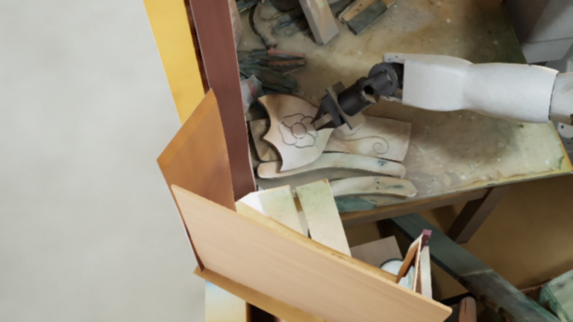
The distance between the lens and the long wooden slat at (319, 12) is 1.66 m.
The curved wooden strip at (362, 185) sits 1.51 m from the camera.
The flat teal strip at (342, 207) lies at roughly 1.51 m from the camera.
